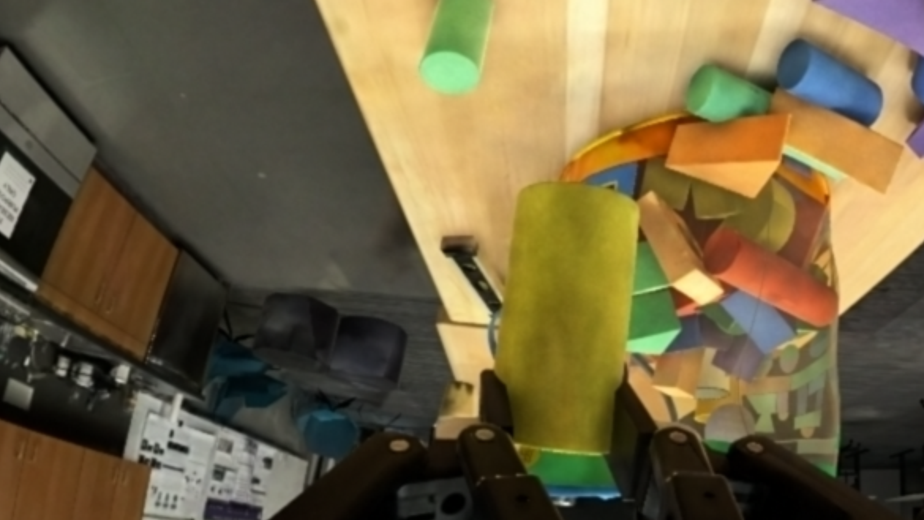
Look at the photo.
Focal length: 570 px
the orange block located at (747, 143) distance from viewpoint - 13.3in
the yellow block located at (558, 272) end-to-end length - 2.9in
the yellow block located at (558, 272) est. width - 1.4in
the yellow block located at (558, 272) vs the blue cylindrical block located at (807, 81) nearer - the yellow block
